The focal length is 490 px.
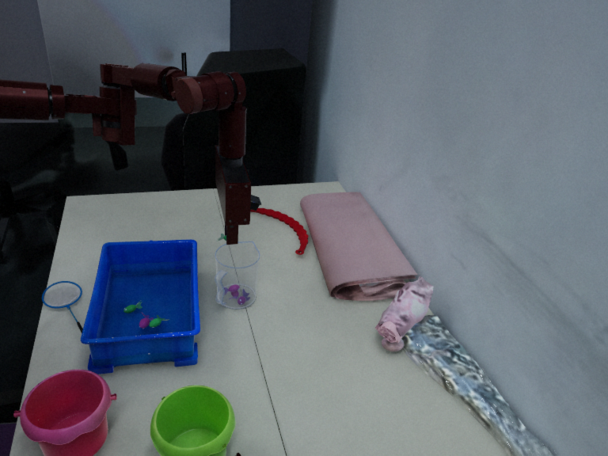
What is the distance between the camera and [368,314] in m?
1.070

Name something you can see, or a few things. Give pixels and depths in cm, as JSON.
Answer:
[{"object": "green bucket", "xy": [181, 423], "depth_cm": 78.0}, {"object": "pink bucket", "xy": [78, 393], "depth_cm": 78.6}, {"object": "clear cup", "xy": [235, 271], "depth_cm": 98.8}, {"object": "blue net", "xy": [50, 296], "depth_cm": 102.5}, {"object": "folded pink sheet", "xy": [362, 243], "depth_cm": 122.2}, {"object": "clear plastic bag", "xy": [427, 344], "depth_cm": 98.5}]

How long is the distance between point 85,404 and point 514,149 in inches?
32.38

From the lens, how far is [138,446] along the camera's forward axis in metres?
0.769

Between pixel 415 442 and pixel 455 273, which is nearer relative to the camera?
pixel 415 442

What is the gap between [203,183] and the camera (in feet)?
6.546

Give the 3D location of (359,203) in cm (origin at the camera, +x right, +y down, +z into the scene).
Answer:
(16.0, -6.9, 138.4)

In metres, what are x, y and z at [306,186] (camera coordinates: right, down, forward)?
(0.009, -0.133, 1.553)

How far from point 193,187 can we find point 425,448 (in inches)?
57.37

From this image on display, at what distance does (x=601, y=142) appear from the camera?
2.118ft

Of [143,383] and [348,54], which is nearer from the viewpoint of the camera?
[143,383]

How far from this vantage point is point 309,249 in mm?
1259

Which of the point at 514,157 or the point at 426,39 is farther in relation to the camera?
the point at 426,39

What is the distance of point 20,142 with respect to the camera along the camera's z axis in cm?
222.9

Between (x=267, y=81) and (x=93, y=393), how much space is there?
53.06 inches

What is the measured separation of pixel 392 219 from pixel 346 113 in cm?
42.2

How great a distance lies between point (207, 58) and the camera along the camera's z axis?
2.015 metres

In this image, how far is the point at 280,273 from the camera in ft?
3.824
